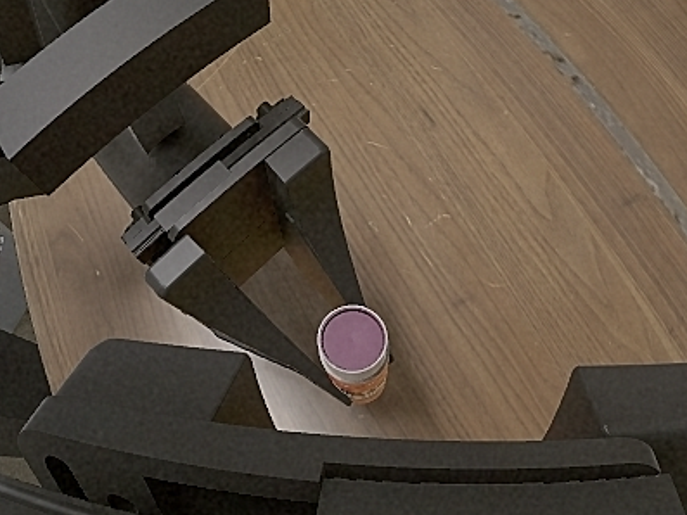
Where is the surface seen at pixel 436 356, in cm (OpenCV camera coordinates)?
(5.7, 6.2, 31.8)

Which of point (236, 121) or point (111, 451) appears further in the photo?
point (236, 121)

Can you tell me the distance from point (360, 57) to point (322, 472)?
40.3cm

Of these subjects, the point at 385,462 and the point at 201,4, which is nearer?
the point at 385,462

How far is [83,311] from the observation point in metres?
0.337

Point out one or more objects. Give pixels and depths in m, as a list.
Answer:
- glue stick (343, 346): 0.180 m

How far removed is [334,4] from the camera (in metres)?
0.424

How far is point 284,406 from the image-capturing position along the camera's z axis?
312mm

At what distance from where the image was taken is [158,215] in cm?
16.5

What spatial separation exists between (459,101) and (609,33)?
179 millimetres

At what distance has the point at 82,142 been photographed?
0.137 meters

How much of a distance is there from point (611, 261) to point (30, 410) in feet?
2.401

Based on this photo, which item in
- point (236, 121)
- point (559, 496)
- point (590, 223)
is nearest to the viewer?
point (559, 496)

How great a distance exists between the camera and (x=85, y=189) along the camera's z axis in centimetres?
37.0

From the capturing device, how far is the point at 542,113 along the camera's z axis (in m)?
0.378

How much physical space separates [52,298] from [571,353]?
36.1 cm

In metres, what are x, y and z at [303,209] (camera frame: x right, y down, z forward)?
(-0.014, -0.017, 0.188)

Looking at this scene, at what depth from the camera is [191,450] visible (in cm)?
4.0
